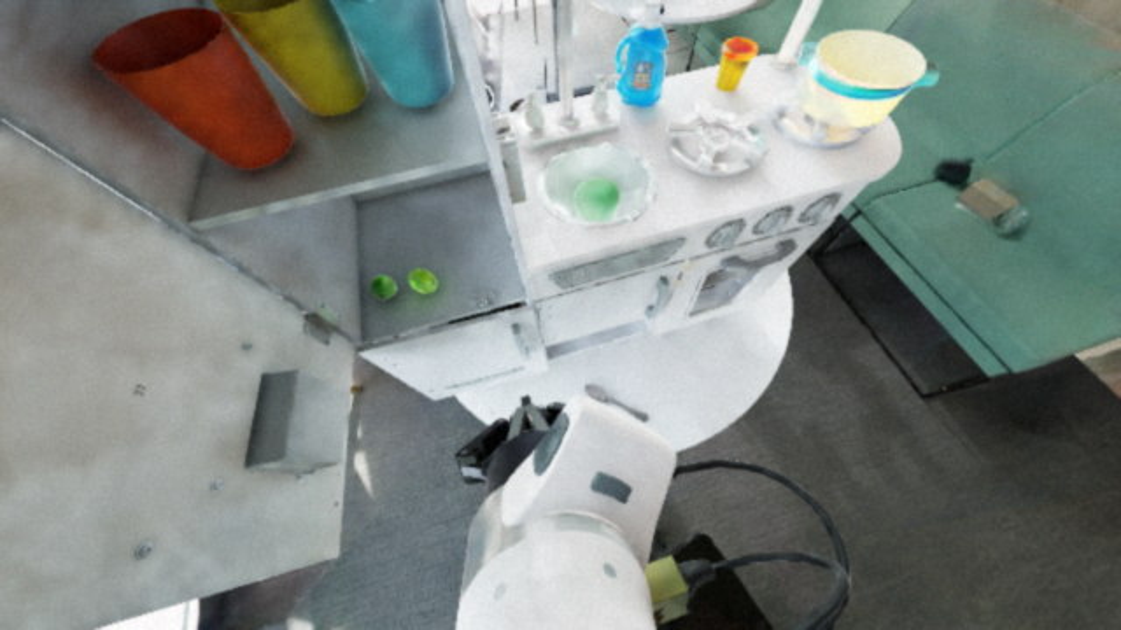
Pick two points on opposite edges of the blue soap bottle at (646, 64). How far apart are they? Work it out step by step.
Physical span ≈ 7.3 cm
Edges: (615, 61), (665, 66)
Span in the image = √((665 - 615)² + (66 - 61)²) = 50 px
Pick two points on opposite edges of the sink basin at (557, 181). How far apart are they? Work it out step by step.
Physical span ≈ 16.6 cm
Edges: (535, 185), (658, 185)
Span in the image = 658 - 535 = 123 px
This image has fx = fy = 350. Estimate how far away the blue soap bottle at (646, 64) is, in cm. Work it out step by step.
Depth = focal length · physical span / span in the image = 350 · 7.3 / 50 = 51.1 cm
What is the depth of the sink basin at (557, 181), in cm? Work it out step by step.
Depth = focal length · physical span / span in the image = 350 · 16.6 / 123 = 47.2 cm
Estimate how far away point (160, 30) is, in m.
0.247
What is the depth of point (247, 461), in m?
0.290
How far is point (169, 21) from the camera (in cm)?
24.6
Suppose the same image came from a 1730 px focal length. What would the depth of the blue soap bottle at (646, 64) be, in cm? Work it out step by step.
Depth = focal length · physical span / span in the image = 1730 · 7.3 / 50 = 252.6 cm
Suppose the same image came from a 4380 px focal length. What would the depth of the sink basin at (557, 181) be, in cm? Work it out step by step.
Depth = focal length · physical span / span in the image = 4380 · 16.6 / 123 = 591.1 cm
